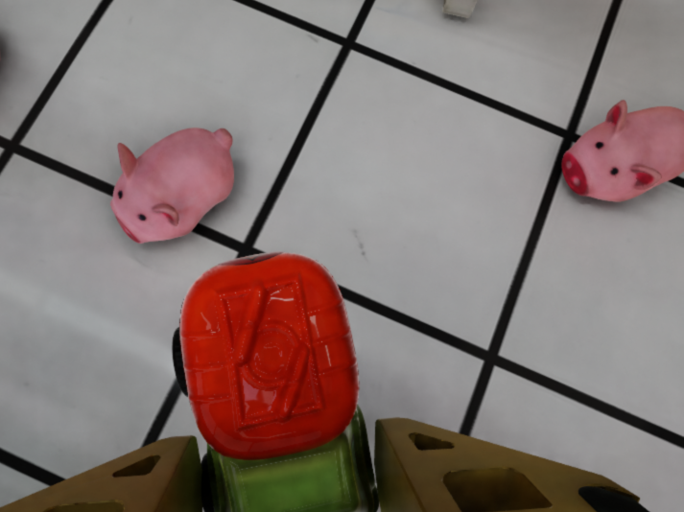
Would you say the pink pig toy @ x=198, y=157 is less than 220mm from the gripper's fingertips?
Yes.
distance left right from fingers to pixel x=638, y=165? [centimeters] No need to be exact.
13cm right, more or less.
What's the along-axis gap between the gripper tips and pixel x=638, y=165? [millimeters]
Still 108mm.
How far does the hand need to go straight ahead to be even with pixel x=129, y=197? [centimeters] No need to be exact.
Estimated 11cm.
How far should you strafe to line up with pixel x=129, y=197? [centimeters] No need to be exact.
I'd say 5cm left.
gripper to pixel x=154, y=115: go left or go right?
Going by the photo, left.
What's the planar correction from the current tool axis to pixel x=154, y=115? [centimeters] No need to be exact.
Move 5cm left and 3cm up.
